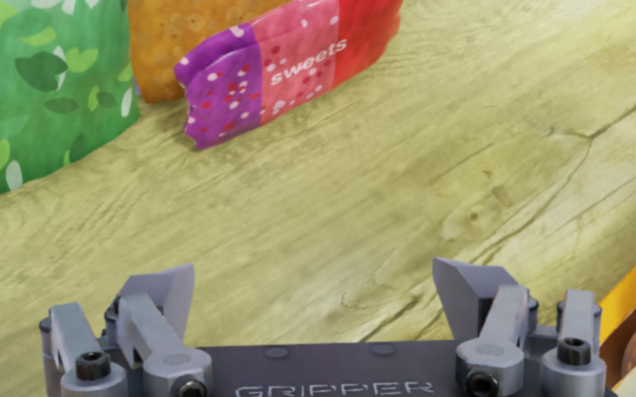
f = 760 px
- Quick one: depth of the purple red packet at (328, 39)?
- around 45.4cm
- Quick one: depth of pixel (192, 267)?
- around 22.8cm
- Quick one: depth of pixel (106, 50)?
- around 41.8cm
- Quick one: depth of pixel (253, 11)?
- around 46.0cm
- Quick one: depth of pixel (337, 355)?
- around 14.1cm
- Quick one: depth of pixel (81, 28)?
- around 39.4cm
